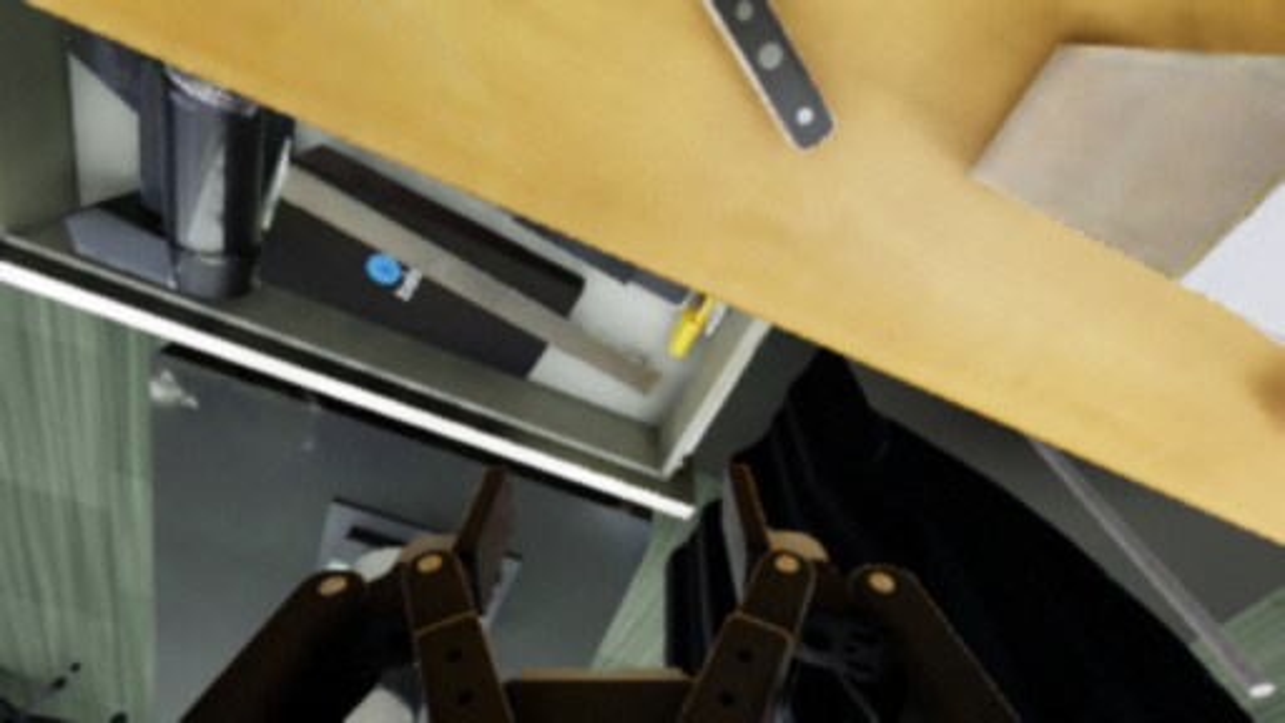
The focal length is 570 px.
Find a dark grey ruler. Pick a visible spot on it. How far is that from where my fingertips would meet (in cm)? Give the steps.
Where the fingertips would meet: at (618, 482), depth ≈ 17.6 cm
Dark grey ruler: at (340, 214), depth ≈ 38.8 cm
Ahead = object depth − fingertip depth = 38.8 − 17.6 = 21.2 cm
Right of the fingertips ≈ -20.0 cm
Down from the fingertips ≈ -13.8 cm
Straight-line distance = √(ahead² + right² + down²) = √(21.2² + (-20.0)² + (-13.8)²) = 32.2 cm
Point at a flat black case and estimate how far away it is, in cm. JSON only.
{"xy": [375, 176], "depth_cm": 40.1}
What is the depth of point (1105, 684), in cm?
55.2
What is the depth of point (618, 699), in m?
0.098
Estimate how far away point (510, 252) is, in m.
0.415
